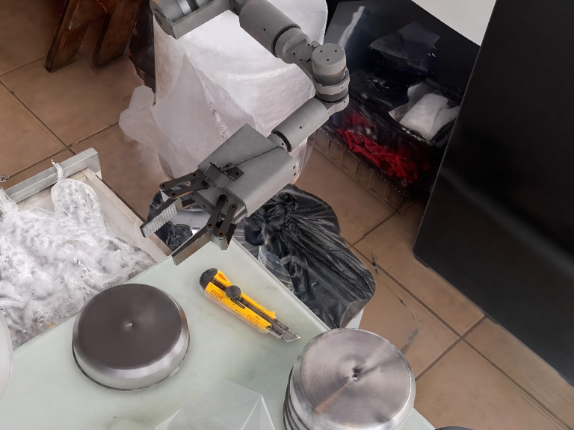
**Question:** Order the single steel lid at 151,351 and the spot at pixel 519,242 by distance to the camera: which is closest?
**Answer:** The single steel lid at 151,351

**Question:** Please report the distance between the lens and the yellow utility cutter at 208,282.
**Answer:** 115 cm

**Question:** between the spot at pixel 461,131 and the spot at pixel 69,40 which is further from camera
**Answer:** The spot at pixel 69,40

